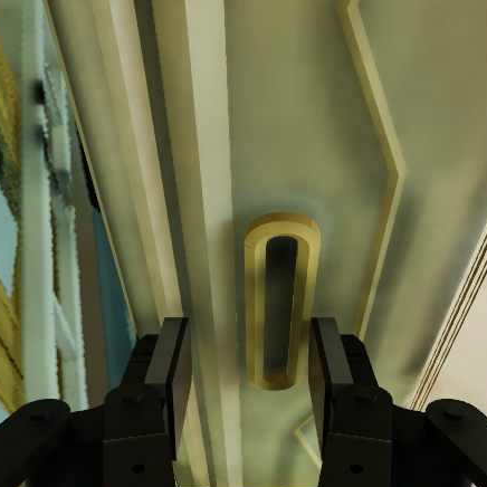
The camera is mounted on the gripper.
<question>Camera view: the spot at <198, 361> left or right of the gripper? Return JSON.</question>
<answer>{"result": "left"}</answer>
<question>Sideways, where's the spot at <91, 393> compared to the fingertips? Measure in m. Roughly is fine. Return JSON. Positive means right.</question>
<answer>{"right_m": -0.05}</answer>
<question>How far ahead, along the approach direction, is the spot at <257, 354> from the gripper fingers? Measure in m. Roughly is fine. Return JSON.</question>
<answer>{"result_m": 0.01}</answer>
<question>Tell me whether the spot at <91, 393> is above or below the gripper axis in the wrist view, and how far. Measure in m. Roughly is fine. Return JSON. Positive means down.</question>
<answer>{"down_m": 0.02}</answer>
